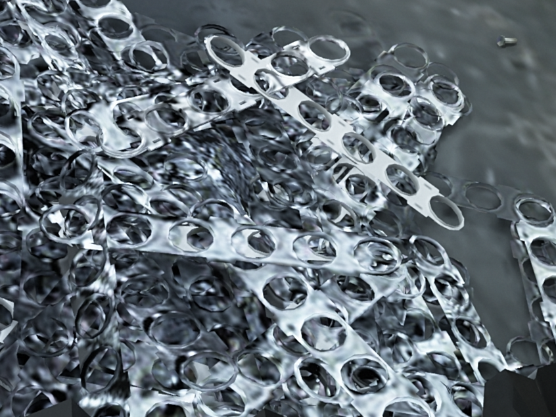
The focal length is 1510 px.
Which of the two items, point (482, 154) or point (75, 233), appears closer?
point (75, 233)

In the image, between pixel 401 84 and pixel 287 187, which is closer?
pixel 287 187

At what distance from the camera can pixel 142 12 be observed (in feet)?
2.061

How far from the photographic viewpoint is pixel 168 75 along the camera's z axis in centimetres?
58.5

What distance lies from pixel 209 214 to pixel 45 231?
0.205 feet

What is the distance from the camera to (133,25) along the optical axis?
60.5 cm

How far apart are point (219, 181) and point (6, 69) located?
0.086 meters

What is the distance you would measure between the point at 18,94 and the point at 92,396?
12.6cm

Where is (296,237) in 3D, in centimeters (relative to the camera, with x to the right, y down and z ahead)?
(0.6, 0.9, 48.5)

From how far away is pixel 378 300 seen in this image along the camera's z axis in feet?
1.683

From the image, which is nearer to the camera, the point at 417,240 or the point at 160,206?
the point at 160,206

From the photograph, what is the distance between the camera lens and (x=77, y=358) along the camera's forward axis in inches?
18.10

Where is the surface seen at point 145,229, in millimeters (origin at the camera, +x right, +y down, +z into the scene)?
(-44, 7, 502)

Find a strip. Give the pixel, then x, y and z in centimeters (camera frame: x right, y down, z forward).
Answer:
(231,94), at (-1.7, -4.1, 54.5)

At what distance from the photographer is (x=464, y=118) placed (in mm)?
627

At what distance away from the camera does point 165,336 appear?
476mm

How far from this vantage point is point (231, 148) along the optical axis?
0.564 meters

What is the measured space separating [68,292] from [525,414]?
225mm
